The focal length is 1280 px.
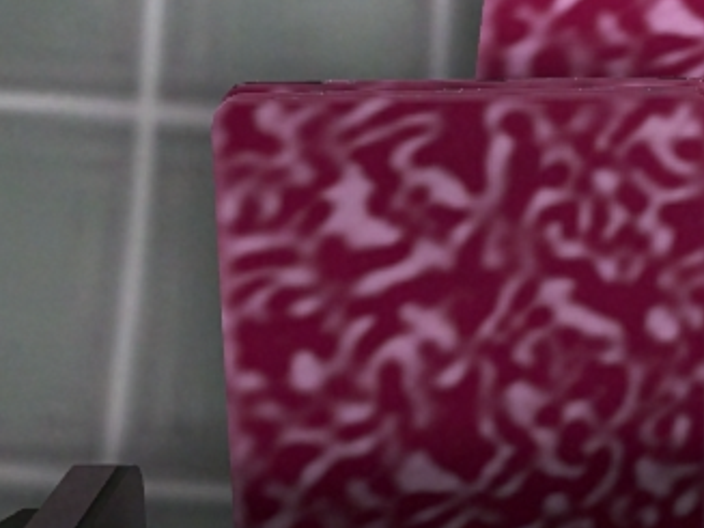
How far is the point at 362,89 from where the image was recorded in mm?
144

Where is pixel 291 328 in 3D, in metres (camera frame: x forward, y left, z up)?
(0.150, 0.007, -0.007)

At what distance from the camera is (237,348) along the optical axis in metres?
0.152

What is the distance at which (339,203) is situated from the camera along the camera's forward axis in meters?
0.146

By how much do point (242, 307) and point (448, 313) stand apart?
0.079 feet

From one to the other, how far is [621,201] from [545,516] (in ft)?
0.129

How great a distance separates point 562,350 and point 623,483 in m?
0.018

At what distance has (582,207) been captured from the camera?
0.144m

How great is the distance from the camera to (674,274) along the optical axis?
14.5cm

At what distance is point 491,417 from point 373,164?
0.033 meters

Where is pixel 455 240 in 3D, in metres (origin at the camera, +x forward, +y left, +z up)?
(0.146, -0.012, 0.003)

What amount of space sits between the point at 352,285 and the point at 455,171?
1.8 centimetres

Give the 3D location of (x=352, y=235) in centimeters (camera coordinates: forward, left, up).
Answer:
(14.7, 0.0, 0.3)

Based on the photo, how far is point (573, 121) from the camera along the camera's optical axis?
141 mm

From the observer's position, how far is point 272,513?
0.513 feet

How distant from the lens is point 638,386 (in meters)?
0.149

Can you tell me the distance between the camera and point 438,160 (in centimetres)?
14.4
